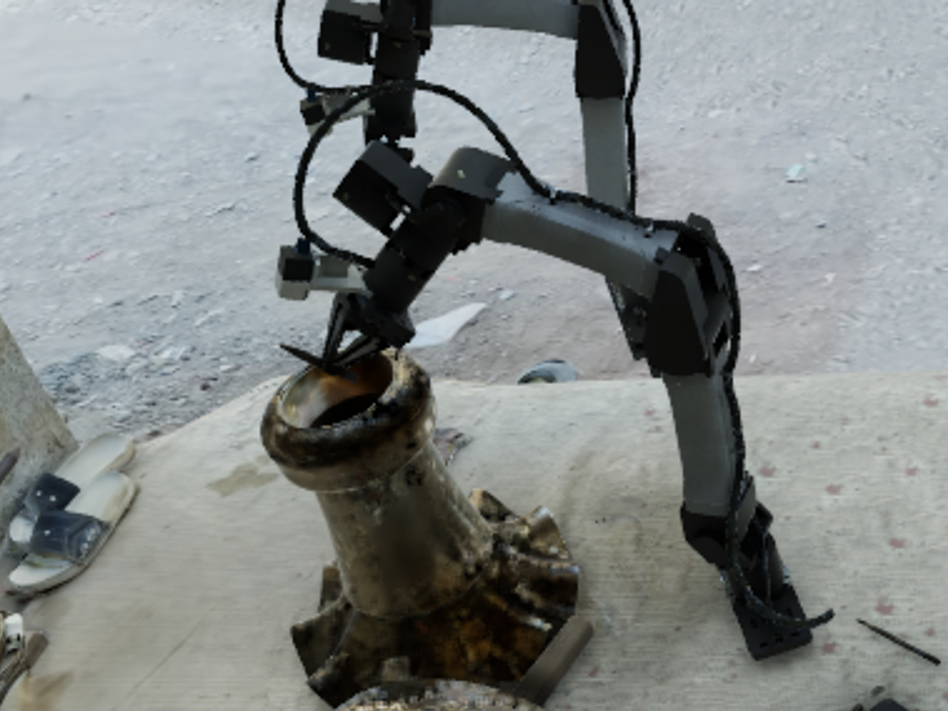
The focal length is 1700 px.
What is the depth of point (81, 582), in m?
2.29
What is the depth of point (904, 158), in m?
3.26
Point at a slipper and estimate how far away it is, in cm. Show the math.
Position in the image: (113, 449)
Edges: (10, 530), (122, 435)
Size in the image = √((122 - 10)² + (530 - 435)²) = 147 px
Physical size ≈ 21.9 cm
Distance from the camera = focal length · physical size / size in the image = 1700 · 21.9 / 147 = 253.3 cm
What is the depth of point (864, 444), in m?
2.03
